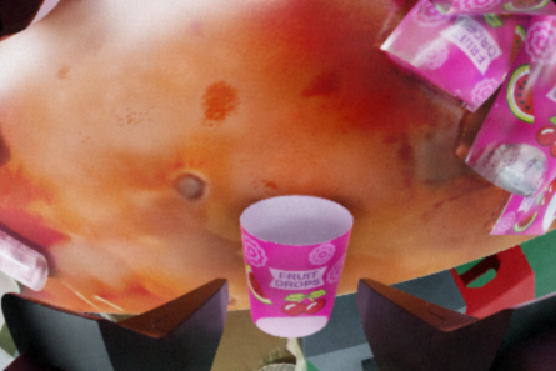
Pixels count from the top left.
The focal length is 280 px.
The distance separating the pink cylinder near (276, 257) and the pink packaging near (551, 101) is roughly 4 inches.
